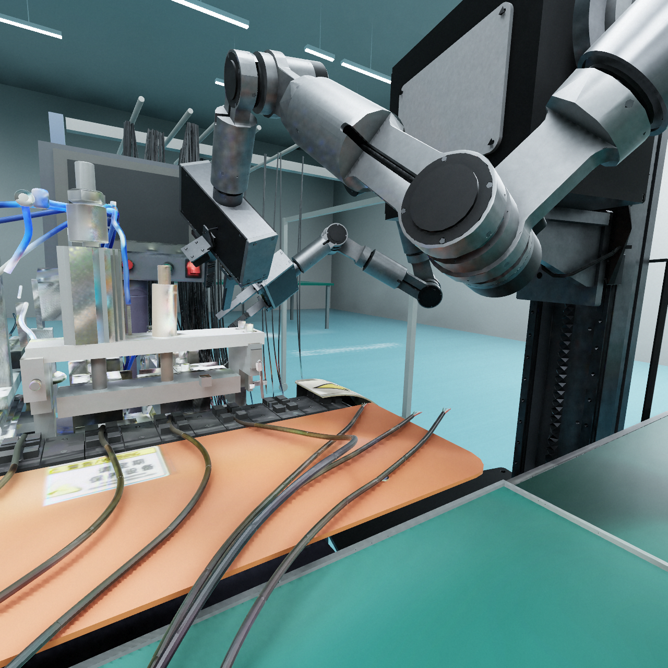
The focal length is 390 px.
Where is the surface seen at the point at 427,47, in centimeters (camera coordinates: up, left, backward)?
(38.2, -12.4, -51.9)

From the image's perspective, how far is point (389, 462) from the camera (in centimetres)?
28.6

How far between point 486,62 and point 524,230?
0.281 m

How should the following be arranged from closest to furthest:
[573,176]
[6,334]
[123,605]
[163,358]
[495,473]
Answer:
[123,605] < [573,176] < [163,358] < [6,334] < [495,473]

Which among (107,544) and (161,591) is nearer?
(161,591)

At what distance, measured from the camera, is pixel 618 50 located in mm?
209

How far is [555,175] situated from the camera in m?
0.241

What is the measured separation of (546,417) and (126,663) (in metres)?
0.717

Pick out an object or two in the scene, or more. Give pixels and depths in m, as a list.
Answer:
- light grey machine (99,304): 0.282 m
- dark fixture (287,412): 0.373 m
- black cable (303,541): 0.190 m

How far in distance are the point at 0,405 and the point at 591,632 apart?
1.489ft

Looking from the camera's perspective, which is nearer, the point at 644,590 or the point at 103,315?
the point at 644,590

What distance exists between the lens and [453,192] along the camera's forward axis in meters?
0.230

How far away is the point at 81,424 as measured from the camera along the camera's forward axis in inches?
13.98

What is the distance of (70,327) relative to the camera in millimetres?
273

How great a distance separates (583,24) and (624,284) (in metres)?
0.362

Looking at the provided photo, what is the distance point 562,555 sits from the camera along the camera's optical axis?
221mm

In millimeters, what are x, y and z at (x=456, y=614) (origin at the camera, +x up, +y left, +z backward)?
(-129, -57, -180)

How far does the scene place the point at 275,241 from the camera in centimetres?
48.0
